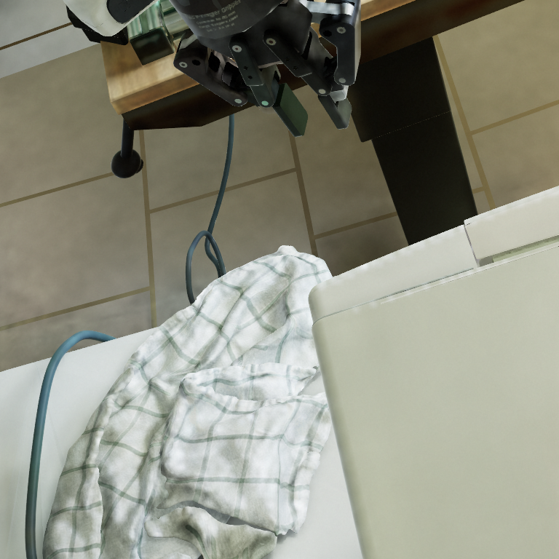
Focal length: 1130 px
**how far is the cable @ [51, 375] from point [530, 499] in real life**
59.3 centimetres

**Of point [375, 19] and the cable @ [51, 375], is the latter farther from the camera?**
No

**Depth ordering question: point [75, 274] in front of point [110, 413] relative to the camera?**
No

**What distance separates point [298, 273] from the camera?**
101.9 centimetres

